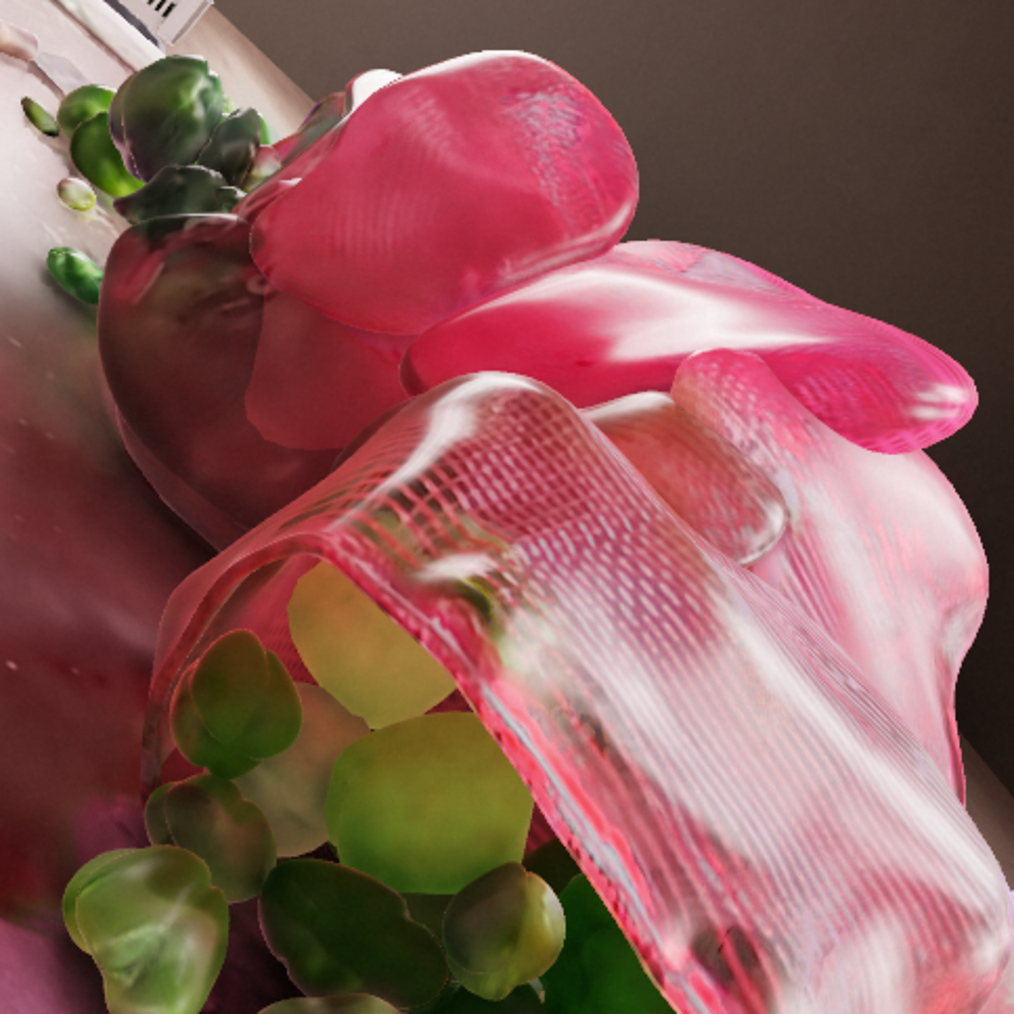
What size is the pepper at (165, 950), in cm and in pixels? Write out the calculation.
True size ≈ 6.4 cm
Edges: (114, 850), (197, 1013)
Apparent size = √((197 - 114)² + (1013 - 850)²) = 183 px
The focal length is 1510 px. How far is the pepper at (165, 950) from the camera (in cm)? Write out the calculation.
Distance = focal length · true size / apparent size = 1510 · 6.4 / 183 = 52.8 cm
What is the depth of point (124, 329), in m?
0.829
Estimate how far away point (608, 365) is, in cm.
65.5
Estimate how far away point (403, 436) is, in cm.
51.0
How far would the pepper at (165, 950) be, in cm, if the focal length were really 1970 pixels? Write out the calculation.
Distance = focal length · true size / apparent size = 1970 · 6.4 / 183 = 68.9 cm
